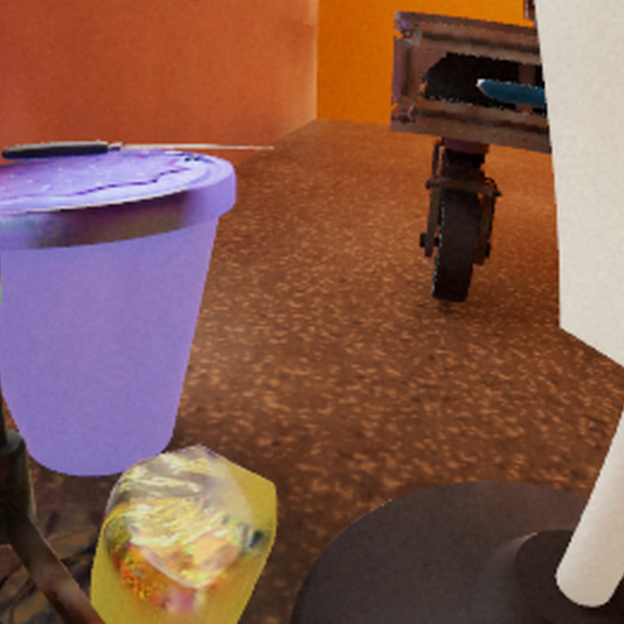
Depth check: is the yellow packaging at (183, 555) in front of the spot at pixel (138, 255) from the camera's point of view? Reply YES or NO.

YES

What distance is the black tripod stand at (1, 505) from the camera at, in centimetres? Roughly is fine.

About 25 cm from the camera.

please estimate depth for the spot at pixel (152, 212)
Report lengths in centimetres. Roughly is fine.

Roughly 36 cm from the viewpoint.

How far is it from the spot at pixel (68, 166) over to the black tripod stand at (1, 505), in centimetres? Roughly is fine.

Somewhere around 30 cm.

